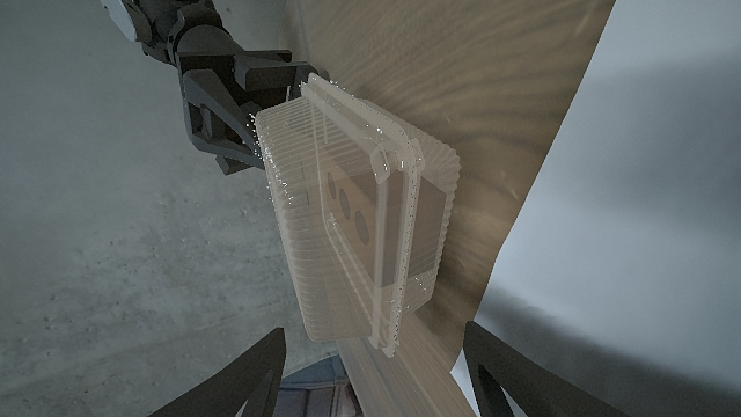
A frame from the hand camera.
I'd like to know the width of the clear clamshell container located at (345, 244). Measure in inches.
Approximately 3.8 inches.
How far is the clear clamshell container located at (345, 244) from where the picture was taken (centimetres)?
Approximately 11.3 centimetres.
